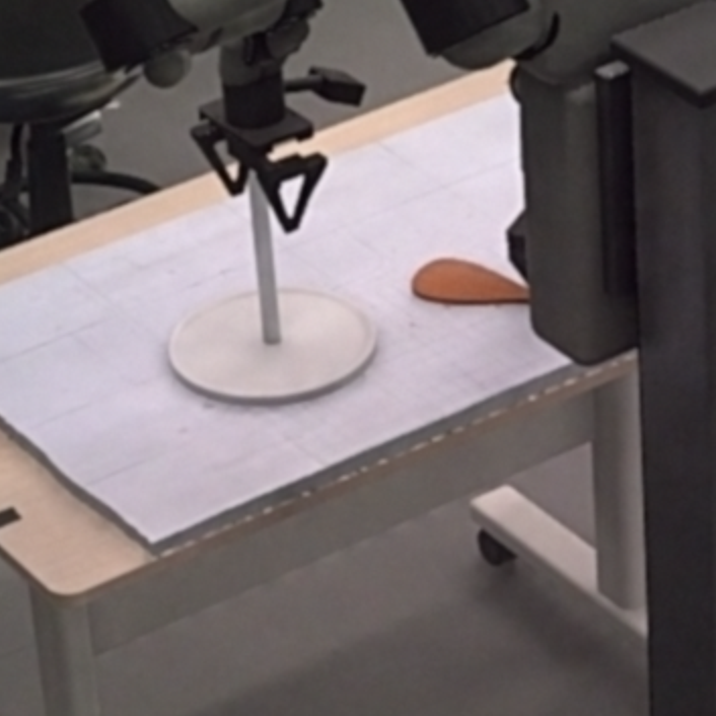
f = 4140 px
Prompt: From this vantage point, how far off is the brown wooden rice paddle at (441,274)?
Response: 4.23 m

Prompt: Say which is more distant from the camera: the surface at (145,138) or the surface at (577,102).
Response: The surface at (145,138)

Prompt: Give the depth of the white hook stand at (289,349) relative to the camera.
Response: 4.12 m

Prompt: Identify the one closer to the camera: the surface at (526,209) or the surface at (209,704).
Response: The surface at (526,209)

